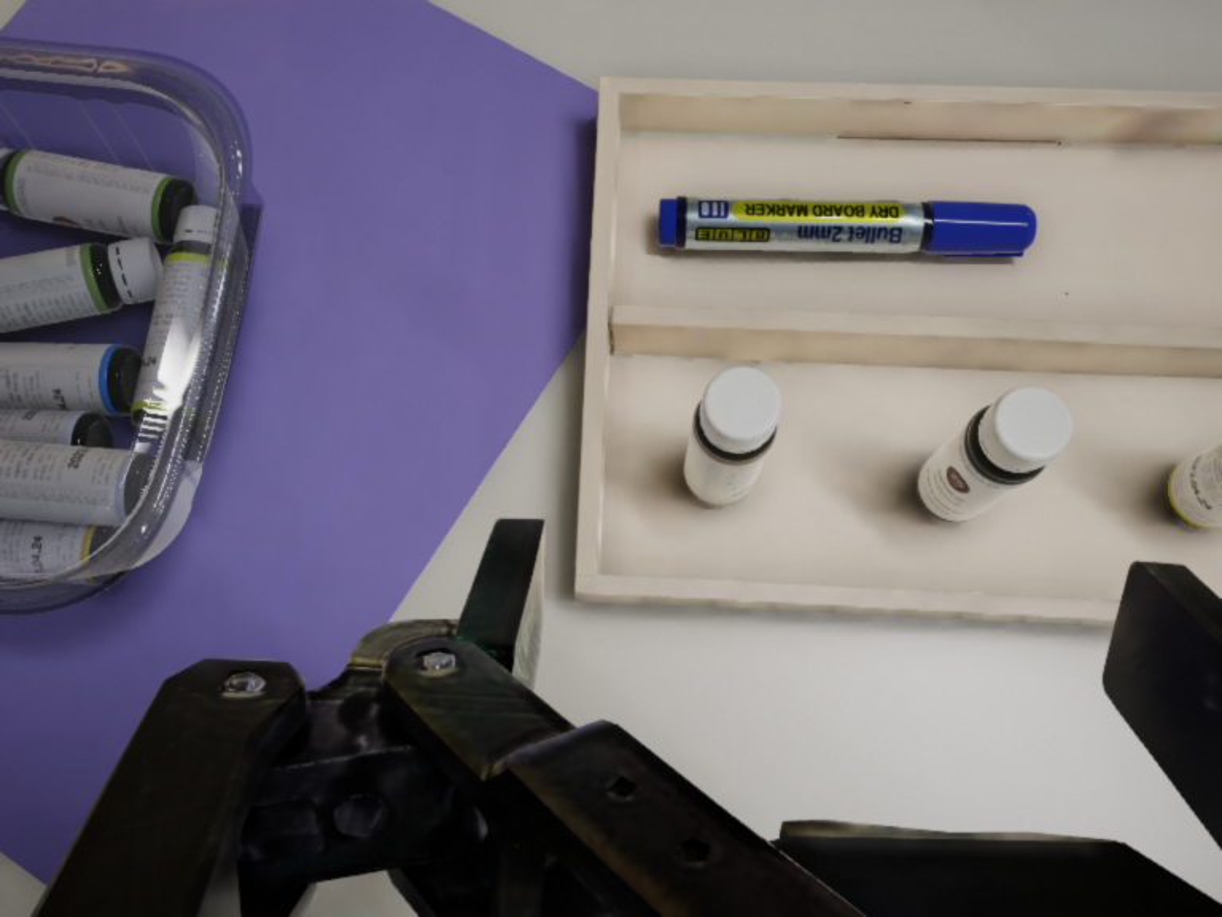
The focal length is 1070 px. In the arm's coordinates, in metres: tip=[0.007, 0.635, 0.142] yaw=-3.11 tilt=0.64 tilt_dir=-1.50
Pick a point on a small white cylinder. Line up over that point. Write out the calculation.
Small white cylinder: at (942, 487)
Spot straight below the gripper: (720, 661)
Offset right in the image ≈ 0.065 m
Offset up in the image ≈ 0.055 m
Image right, in the arm's axes = (cos(yaw), sin(yaw)) = (cos(-3.11), sin(-3.11)) = (-1.000, -0.032)
Image up, in the arm's axes = (-sin(yaw), cos(yaw)) = (0.032, -1.000)
Move = offset right * image right + offset up * image up = 0.065 * (-1.000, -0.032) + 0.055 * (0.032, -1.000) = (-0.063, -0.057) m
New position = tip + move = (0.007, 0.635) + (-0.063, -0.057) = (-0.056, 0.578) m
Distance to move = sqrt((-0.063)^2 + (-0.057)^2) = 0.085 m
Lined up to begin with (within 0.02 m)? 0.085 >= 0.02, so no
